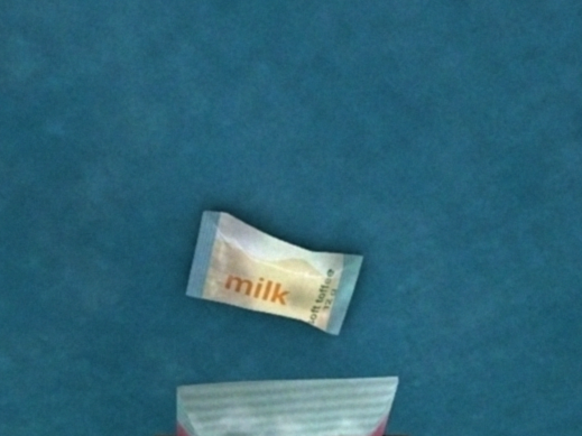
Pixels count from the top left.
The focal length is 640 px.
The distance from the camera to the spot at (554, 328) minus the distance to the spot at (61, 46) comes out to 0.056 m.
Going straight from the spot at (19, 362) to the spot at (19, 123) covers 0.122 m.
The spot at (249, 38) lies at a distance from the spot at (91, 396) of about 0.193 m.
The spot at (19, 362) lies at roughly 0.306 m from the camera.
Comparing how far the spot at (91, 396) and the spot at (33, 109) are from the camera, the farther is the spot at (91, 396).
The distance between the lens and the spot at (249, 38) is 0.244 m.
The spot at (33, 109) and the spot at (554, 328) sit about 0.250 m from each other.
The scene depth at the spot at (19, 123) is 0.257 m.
